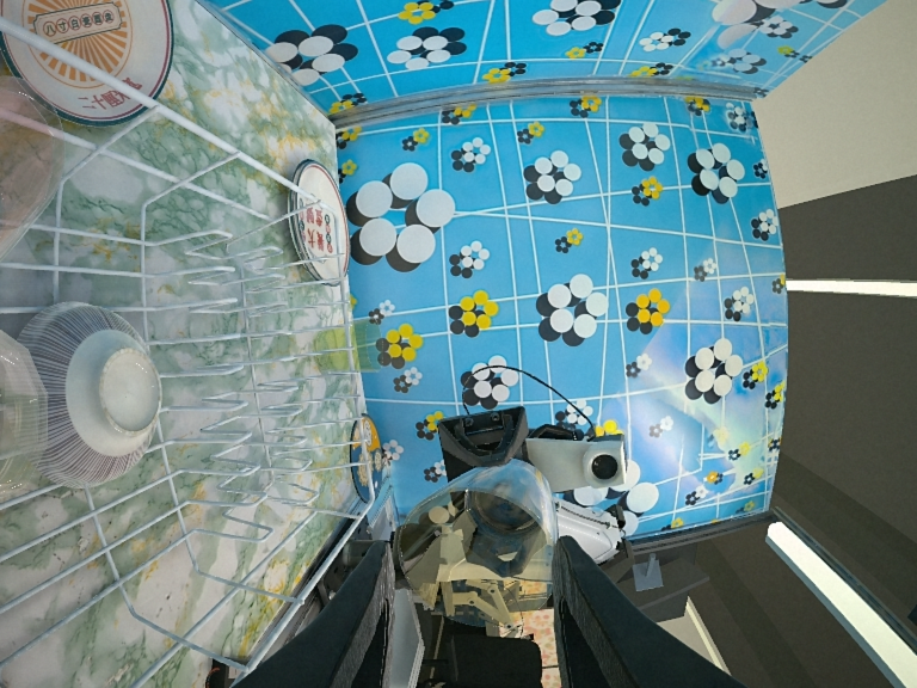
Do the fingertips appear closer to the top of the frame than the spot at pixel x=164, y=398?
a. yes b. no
b
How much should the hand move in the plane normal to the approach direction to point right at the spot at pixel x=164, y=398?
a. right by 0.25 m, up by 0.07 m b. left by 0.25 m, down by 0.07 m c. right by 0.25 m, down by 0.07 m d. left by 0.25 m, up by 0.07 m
b
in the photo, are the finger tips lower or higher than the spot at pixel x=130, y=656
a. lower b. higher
b
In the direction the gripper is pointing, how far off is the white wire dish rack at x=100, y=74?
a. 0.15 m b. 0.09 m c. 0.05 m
b
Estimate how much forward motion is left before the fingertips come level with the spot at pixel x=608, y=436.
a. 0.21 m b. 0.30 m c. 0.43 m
a
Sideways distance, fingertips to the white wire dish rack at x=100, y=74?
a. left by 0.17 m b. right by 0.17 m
a
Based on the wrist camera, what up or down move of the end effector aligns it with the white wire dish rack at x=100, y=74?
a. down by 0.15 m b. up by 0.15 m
b
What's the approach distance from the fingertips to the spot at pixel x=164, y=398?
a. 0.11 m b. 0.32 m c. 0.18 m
c
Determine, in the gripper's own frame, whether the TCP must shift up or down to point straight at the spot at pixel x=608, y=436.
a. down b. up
a
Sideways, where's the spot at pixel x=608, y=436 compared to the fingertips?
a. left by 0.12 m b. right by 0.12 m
b
